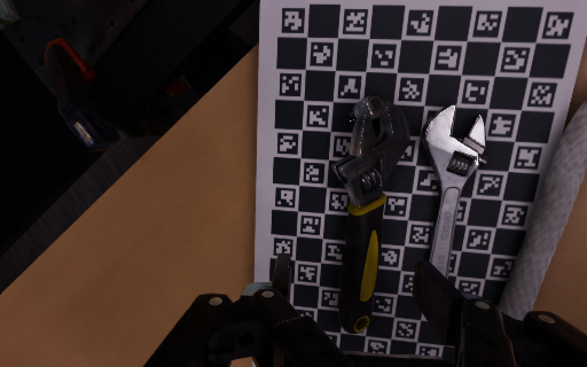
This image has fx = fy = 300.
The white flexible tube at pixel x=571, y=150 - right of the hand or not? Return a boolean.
True
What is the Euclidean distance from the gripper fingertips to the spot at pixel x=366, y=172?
~6.0 cm
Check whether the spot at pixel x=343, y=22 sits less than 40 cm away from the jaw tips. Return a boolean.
True
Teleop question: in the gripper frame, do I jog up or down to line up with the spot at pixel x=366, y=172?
Up
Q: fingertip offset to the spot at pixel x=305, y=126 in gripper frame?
Left: 2.4 cm, up: 7.5 cm, forward: 6.0 cm
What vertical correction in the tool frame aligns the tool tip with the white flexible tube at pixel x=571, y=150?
Up: 6.2 cm
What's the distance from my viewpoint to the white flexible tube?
~17.8 cm
